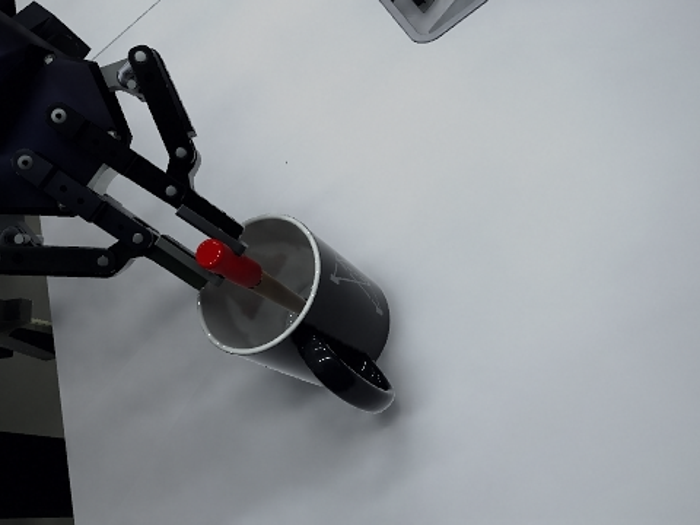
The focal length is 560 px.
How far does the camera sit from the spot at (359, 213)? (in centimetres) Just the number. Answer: 41.4
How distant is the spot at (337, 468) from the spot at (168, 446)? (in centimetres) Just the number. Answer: 14.5
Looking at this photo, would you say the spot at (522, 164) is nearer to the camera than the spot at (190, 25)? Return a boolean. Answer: true
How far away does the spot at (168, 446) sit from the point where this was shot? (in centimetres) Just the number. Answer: 41.6
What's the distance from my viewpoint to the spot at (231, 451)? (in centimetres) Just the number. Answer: 38.9
